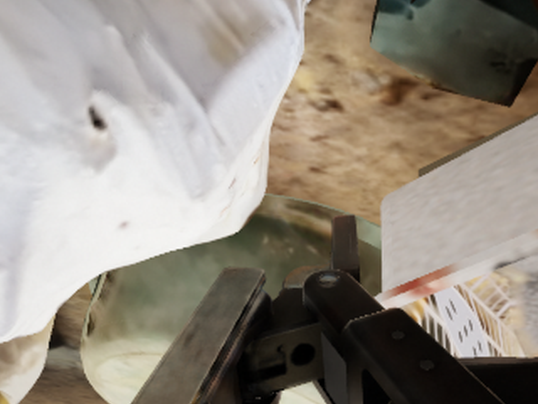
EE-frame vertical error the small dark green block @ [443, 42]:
1.2 inches up.
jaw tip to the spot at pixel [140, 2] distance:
12.4 inches.
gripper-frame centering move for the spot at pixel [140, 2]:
6.9 inches left / 2.4 inches up.
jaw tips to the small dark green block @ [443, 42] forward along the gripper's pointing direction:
11.7 inches.
